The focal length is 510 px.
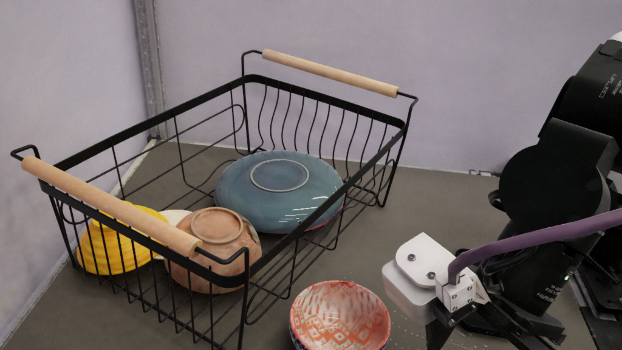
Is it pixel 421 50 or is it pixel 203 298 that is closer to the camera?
pixel 203 298

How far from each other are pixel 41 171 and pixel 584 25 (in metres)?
0.873

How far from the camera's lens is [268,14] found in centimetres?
92.2

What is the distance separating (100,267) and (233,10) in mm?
518

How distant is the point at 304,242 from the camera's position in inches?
30.32

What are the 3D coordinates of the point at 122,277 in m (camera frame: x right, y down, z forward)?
(-0.255, 0.139, 0.685)

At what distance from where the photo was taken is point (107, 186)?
0.887m

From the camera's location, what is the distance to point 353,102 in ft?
3.283

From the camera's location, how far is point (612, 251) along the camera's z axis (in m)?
0.692

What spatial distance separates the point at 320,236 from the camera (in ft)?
2.573

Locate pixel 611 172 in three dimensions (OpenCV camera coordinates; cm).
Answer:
(37.3, -0.3, 62.8)

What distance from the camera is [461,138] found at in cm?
102.1

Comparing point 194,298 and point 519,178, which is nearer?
point 519,178

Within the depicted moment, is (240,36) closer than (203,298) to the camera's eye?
No

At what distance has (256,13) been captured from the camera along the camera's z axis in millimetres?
923

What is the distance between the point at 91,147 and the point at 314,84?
0.460 m

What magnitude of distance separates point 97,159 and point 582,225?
78.6 centimetres
